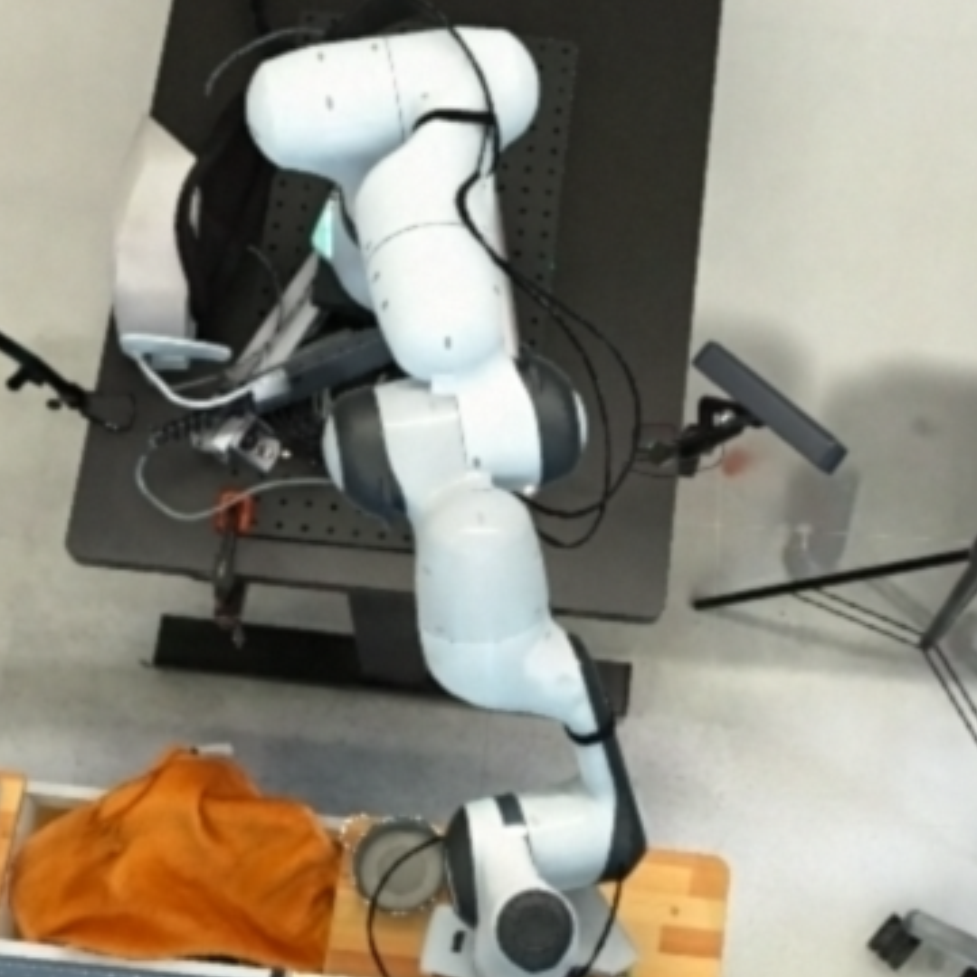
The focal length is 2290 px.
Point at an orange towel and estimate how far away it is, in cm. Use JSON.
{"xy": [88, 886], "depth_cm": 232.0}
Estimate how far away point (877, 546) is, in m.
3.15
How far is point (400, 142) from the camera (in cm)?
202.2
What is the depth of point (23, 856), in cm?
232.1
